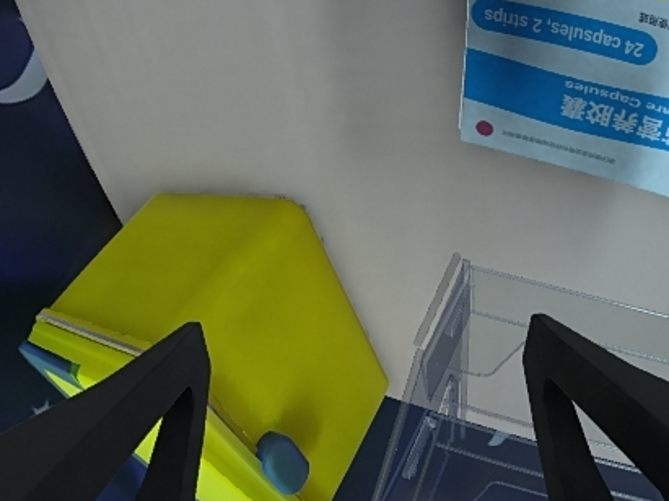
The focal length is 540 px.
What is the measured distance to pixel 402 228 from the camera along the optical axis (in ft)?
0.95

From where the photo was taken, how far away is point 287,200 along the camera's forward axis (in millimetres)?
314

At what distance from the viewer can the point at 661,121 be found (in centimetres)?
15.8

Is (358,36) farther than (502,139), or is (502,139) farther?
(358,36)

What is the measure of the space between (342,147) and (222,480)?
0.617 ft

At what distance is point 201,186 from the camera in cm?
35.2

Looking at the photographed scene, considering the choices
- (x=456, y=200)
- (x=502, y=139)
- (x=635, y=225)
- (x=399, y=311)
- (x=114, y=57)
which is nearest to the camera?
(x=502, y=139)

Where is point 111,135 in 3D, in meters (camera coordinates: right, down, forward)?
(-0.161, -0.082, 0.361)

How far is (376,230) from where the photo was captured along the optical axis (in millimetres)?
302

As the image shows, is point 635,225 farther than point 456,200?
No

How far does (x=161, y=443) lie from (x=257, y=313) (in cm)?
18.5

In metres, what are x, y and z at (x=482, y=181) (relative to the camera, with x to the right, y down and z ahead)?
(0.069, -0.032, 0.243)

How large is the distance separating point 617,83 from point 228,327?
208mm

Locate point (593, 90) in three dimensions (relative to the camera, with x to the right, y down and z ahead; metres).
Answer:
(0.088, -0.055, 0.164)

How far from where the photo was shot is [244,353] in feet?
0.92

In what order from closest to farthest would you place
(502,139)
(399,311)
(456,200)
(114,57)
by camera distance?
(502,139)
(456,200)
(114,57)
(399,311)

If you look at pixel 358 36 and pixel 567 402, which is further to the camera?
pixel 358 36

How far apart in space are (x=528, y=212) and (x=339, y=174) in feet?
0.33

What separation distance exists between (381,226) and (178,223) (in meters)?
0.13

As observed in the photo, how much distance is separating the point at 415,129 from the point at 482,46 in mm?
70

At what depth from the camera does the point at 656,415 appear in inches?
2.42

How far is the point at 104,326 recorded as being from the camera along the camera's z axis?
28.0 cm

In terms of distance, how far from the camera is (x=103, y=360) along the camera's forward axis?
259 mm
